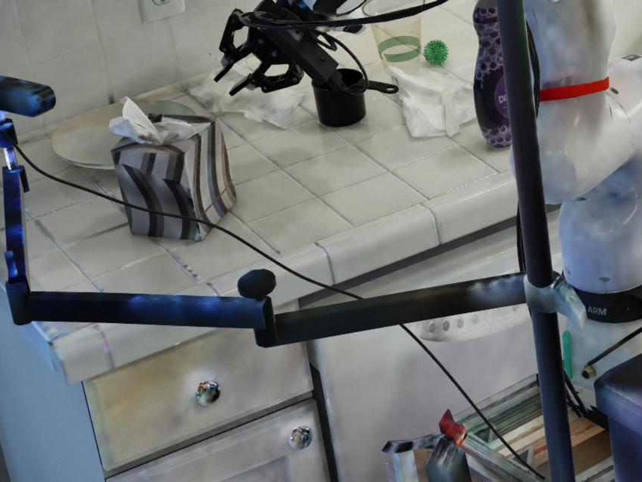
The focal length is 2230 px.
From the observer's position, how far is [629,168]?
2.624 m

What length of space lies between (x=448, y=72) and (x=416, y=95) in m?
0.106

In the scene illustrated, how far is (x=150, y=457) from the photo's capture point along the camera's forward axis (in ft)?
9.583

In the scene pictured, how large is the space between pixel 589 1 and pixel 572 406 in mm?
472

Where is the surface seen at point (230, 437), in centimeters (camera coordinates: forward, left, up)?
(294.5, 11.9, -25.9)

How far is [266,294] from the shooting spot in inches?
89.81

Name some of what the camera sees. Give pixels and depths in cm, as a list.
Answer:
- white paper towel (421, 101): 322.8 cm
- tissue (137, 114): 295.2 cm

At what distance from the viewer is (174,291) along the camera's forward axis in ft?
9.371

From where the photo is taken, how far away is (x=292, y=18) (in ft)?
9.738

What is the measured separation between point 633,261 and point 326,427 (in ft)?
1.846

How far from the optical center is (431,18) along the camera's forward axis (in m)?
3.510

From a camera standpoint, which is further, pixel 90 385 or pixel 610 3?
pixel 90 385

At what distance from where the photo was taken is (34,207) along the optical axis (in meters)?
3.130

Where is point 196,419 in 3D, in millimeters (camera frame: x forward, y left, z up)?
(2903, 163, -233)

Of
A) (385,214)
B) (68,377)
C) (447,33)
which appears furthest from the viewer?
(447,33)

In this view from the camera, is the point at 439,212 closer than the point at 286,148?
Yes

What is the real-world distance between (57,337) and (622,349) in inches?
27.80

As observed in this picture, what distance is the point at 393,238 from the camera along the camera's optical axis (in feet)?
9.575
